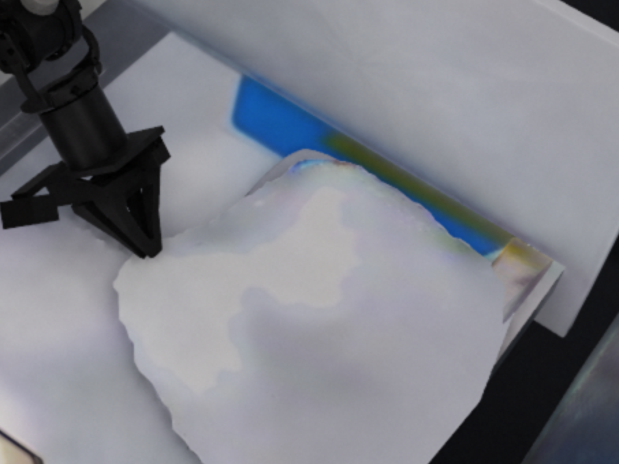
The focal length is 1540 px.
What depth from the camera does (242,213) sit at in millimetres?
1375

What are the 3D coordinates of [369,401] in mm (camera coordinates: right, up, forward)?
(50, -142, 1286)

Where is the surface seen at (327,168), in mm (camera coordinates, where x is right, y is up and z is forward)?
(17, 59, 1437)

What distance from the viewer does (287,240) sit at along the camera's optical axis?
53.87 inches

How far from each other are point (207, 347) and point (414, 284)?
0.207m

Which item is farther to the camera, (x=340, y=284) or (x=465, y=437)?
(x=465, y=437)

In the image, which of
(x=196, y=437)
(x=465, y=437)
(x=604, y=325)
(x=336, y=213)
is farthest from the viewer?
(x=604, y=325)

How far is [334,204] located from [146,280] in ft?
0.666

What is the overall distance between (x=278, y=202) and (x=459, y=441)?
0.899m

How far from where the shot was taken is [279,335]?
130.6 cm

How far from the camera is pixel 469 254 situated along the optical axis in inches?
55.74

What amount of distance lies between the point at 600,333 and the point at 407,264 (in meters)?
1.053

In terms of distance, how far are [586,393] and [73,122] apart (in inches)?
20.79

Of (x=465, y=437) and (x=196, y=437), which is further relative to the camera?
(x=465, y=437)

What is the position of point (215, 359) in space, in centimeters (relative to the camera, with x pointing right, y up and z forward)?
(-7.8, -10.5, 127.6)

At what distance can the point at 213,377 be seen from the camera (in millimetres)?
1266

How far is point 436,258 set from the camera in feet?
4.591

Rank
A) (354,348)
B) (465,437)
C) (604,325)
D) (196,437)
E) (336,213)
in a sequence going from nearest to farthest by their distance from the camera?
(196,437) → (354,348) → (336,213) → (465,437) → (604,325)

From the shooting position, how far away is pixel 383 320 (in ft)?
4.396

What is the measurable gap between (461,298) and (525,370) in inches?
37.47

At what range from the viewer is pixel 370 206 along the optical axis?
1.420 m

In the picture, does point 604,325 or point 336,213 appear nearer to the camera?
point 336,213

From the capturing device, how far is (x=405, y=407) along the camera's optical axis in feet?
4.230
